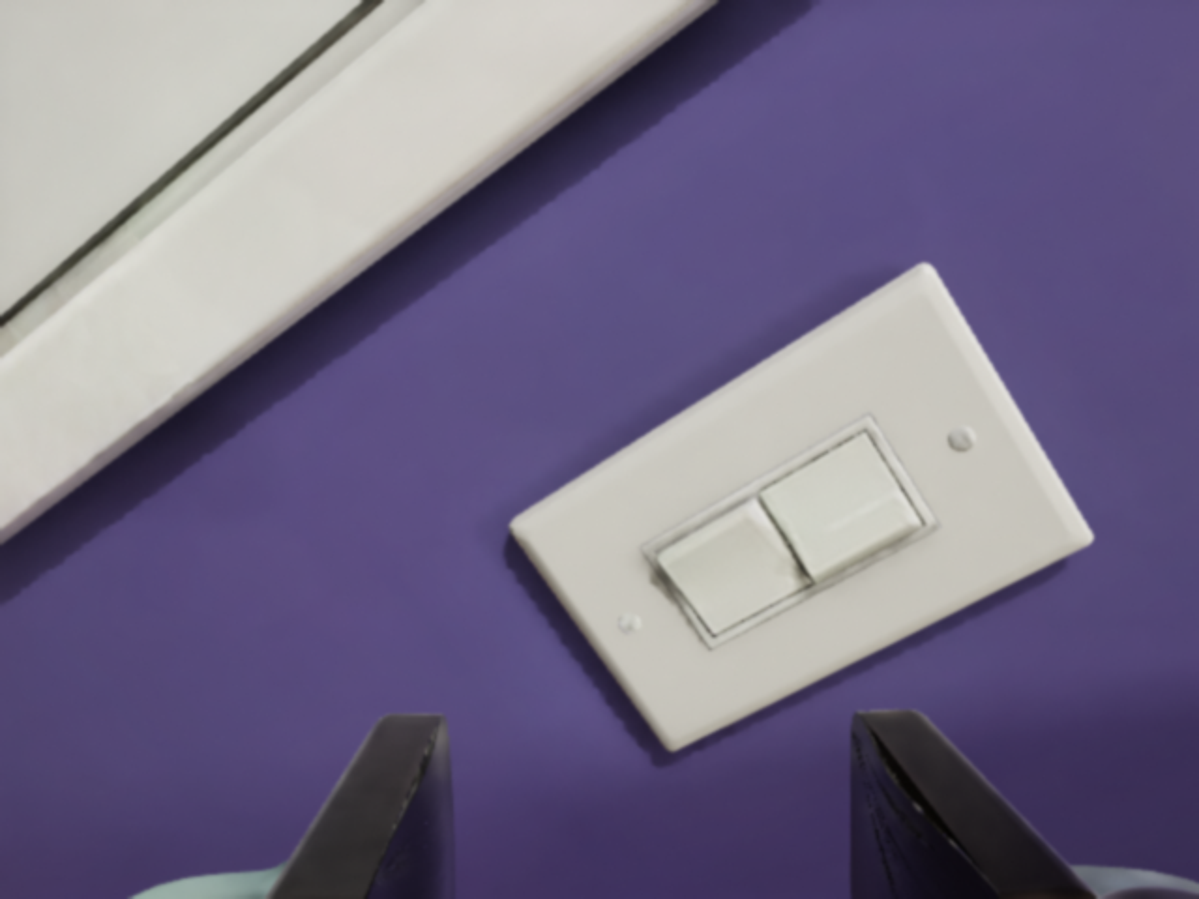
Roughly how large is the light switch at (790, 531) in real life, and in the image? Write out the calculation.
Physical size ≈ 12.4 cm
Opposite edges: (594, 649), (1013, 399)
Size in the image = sqrt((1013 - 594)^2 + (649 - 399)^2) = 488 px
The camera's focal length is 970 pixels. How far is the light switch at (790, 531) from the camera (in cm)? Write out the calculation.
Distance from the camera = focal length * physical size / size in the image = 970 * 12.4 / 488 = 24.6 cm
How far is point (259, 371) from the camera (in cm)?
26.9
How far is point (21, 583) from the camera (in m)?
0.302
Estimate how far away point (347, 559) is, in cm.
28.1
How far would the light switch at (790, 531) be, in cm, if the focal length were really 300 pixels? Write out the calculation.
Distance from the camera = focal length * physical size / size in the image = 300 * 12.4 / 488 = 7.6 cm
